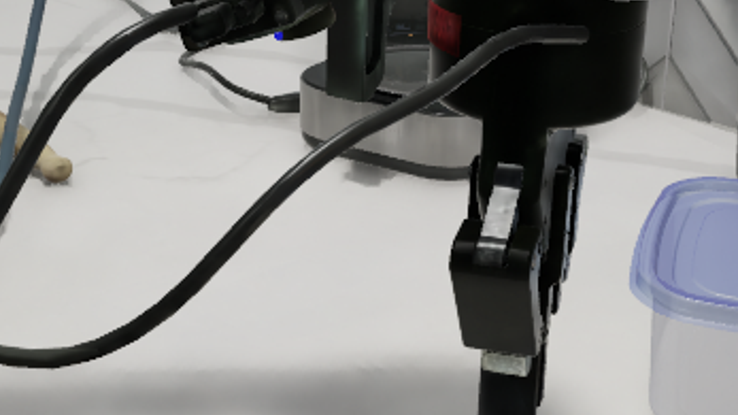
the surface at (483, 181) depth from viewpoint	50 cm
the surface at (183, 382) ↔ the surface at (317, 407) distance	7 cm
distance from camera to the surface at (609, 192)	94 cm
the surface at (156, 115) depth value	104 cm
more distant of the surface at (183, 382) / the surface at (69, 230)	the surface at (69, 230)
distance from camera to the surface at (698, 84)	106 cm
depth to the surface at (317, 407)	69 cm
